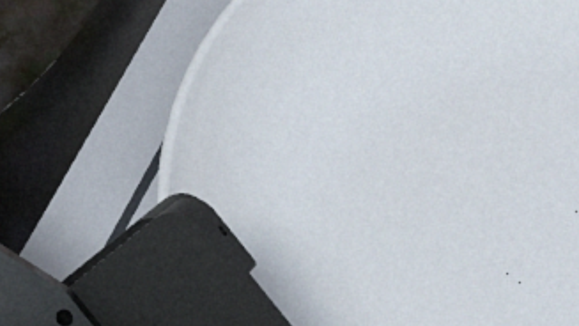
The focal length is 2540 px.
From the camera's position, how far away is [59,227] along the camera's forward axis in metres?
0.64

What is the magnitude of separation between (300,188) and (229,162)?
20mm

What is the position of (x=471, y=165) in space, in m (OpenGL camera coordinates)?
(0.046, -0.001, -0.638)

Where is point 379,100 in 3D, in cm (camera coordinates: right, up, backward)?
(2.3, 1.6, -64.4)

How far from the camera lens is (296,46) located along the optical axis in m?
0.64

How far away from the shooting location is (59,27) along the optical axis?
0.62 metres

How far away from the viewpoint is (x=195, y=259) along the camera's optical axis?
18.60 inches

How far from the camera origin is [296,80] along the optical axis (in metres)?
0.64

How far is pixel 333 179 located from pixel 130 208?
5.3 cm

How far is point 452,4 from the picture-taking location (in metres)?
0.66

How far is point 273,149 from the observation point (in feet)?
2.06

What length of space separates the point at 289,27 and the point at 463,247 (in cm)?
7.1

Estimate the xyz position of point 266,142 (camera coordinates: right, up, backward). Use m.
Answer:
(-0.006, 0.005, -0.627)

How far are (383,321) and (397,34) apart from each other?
0.273 ft

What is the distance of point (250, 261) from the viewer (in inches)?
18.95

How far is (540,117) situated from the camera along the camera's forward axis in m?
0.65
